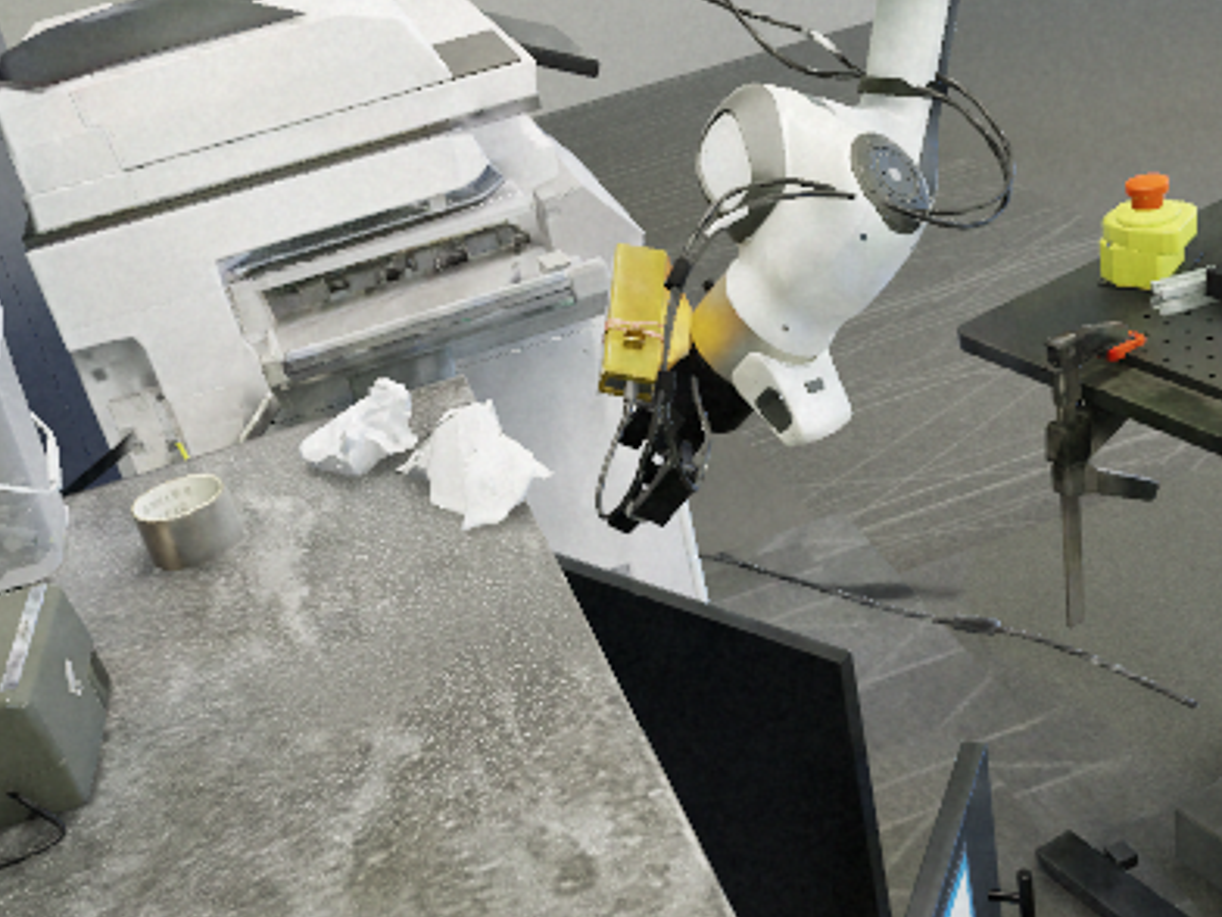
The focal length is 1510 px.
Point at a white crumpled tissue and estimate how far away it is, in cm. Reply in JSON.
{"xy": [475, 481], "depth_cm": 124.9}
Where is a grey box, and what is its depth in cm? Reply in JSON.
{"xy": [23, 647], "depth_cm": 103.6}
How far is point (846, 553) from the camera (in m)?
2.696
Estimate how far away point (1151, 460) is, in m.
2.764
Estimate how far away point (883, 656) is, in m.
2.425
